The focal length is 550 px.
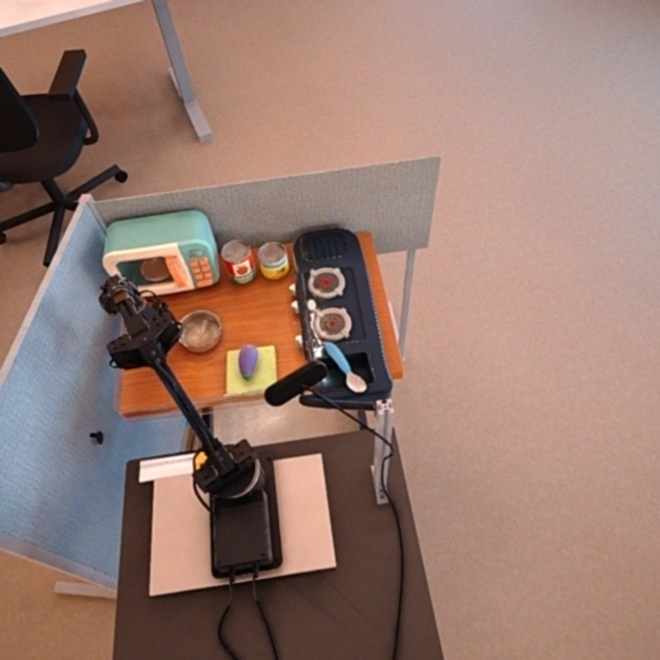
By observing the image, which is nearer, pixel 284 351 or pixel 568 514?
pixel 284 351

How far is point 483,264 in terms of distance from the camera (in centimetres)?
218.8

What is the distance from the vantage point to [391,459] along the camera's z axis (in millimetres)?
1042

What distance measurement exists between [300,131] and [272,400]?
7.405 ft

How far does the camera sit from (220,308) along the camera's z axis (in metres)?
1.249

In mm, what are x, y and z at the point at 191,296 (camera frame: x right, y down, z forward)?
(-324, -79, 1273)

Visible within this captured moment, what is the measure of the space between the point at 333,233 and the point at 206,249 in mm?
304

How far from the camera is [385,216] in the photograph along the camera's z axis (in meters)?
1.324

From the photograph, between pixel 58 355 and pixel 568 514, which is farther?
pixel 568 514

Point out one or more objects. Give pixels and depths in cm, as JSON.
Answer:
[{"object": "teal toy microwave", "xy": [160, 243], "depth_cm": 116.2}, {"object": "tomato sauce can", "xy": [245, 276], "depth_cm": 126.3}, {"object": "blue spoon", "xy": [358, 384], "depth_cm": 107.1}, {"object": "purple toy eggplant", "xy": [247, 369], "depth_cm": 111.9}]

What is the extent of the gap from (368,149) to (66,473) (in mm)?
2000

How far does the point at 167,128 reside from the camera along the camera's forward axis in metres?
2.769

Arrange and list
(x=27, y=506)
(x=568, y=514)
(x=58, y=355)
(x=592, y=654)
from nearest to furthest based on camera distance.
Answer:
(x=27, y=506)
(x=58, y=355)
(x=592, y=654)
(x=568, y=514)

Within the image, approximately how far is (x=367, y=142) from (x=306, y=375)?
214.3 centimetres

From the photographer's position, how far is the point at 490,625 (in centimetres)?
150.4

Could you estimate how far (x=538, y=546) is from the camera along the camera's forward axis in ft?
5.270

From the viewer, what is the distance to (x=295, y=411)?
1.883 metres

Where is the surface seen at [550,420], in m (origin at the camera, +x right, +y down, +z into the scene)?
(0.734, 0.302, 1.816)
